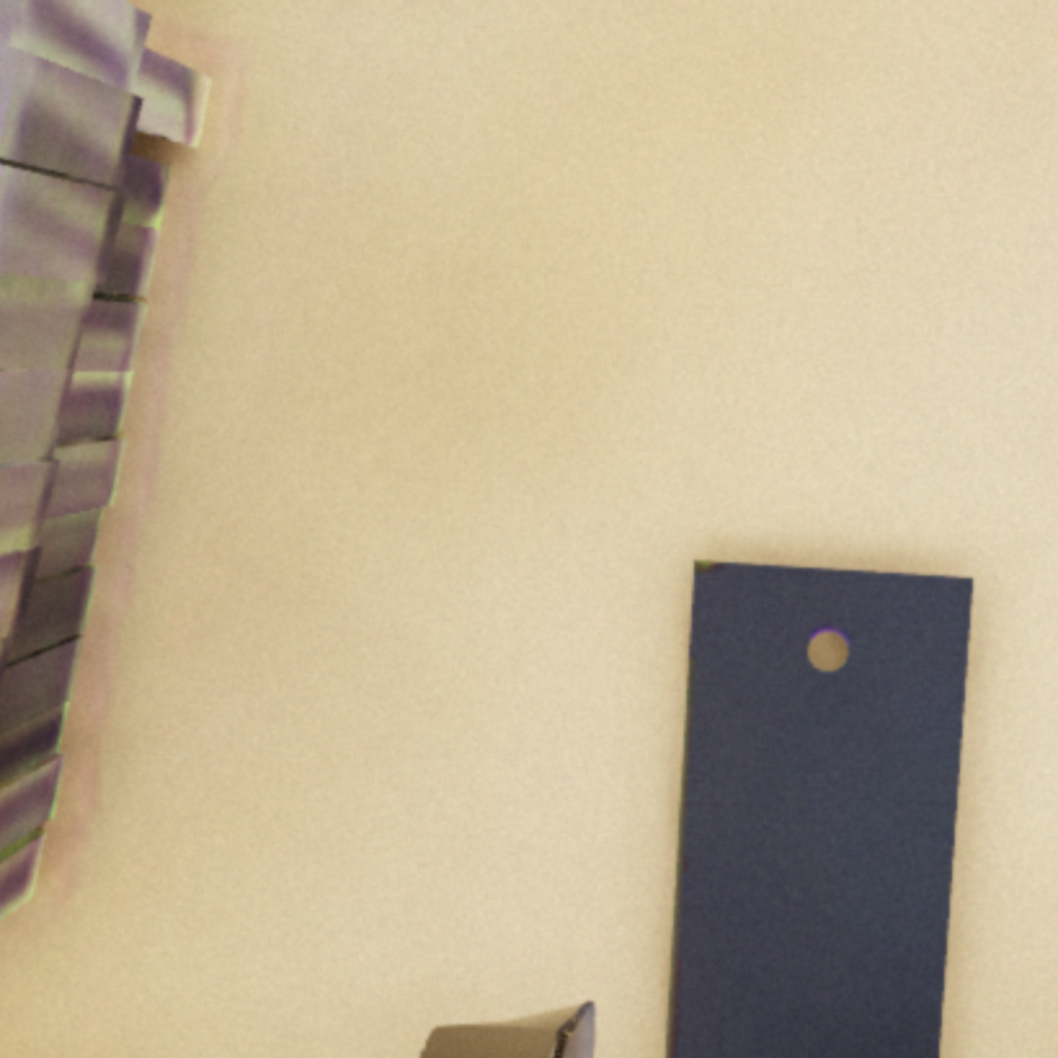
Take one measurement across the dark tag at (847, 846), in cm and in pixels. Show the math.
Real size: about 3.1 cm
Edges: (679, 836), (954, 853)
Size in pixels = sqrt((954 - 679)^2 + (853 - 836)^2) = 276 px
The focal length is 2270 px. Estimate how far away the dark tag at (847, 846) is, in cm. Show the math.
Distance = focal length * real size / size in pixels = 2270 * 3.1 / 276 = 25.5 cm
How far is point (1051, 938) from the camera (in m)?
0.259
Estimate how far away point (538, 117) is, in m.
0.253
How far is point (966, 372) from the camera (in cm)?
25.4
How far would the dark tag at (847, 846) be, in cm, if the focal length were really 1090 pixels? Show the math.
Distance = focal length * real size / size in pixels = 1090 * 3.1 / 276 = 12.2 cm
